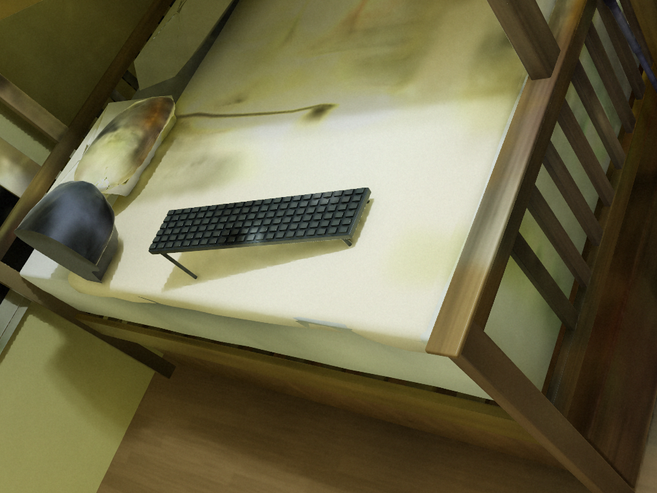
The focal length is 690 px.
The image puts the keyboard at pixel <243, 223> at a depth of 1.60 m.
Out of the spot at <243, 115> and the dark grey pole at pixel <622, 21>, the one further from the camera is the spot at <243, 115>.
Looking through the camera, the spot at <617, 465> is about 1.57 m away.
As the crow flies, the dark grey pole at pixel <622, 21> to the keyboard at pixel <243, 223> is 0.91 m.
The estimated distance from the spot at <458, 217> to the spot at <631, 258> is 0.55 m.
Subtracting the depth of the spot at <458, 217> from that of the spot at <440, 54> gives 0.33 m.
